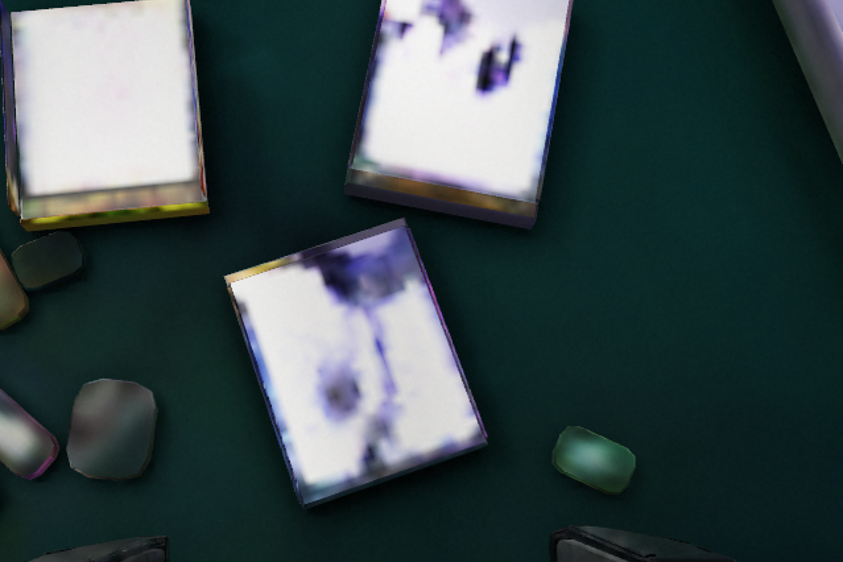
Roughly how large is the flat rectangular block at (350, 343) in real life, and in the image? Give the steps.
Physical size ≈ 3.4 cm
Endpoints: (318, 245), (395, 477)
Size in the image = √((395 - 318)² + (477 - 245)²) = 244 px
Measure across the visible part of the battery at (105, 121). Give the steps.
Physical size ≈ 3.3 cm
Endpoints: (95, 5), (115, 222)
Size in the image = √((115 - 95)² + (222 - 5)²) = 218 px
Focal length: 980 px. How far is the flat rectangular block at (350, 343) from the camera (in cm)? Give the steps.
Depth = focal length × physical size / size in the image = 980 × 3.4 / 244 = 13.7 cm
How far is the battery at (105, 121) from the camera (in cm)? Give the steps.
Depth = focal length × physical size / size in the image = 980 × 3.3 / 218 = 14.8 cm
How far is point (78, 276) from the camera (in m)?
0.141
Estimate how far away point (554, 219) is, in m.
0.143
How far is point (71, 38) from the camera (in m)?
0.142
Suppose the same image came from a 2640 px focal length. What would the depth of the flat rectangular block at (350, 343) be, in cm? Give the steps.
Depth = focal length × physical size / size in the image = 2640 × 3.4 / 244 = 36.8 cm
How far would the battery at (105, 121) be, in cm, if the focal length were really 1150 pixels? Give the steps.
Depth = focal length × physical size / size in the image = 1150 × 3.3 / 218 = 17.4 cm
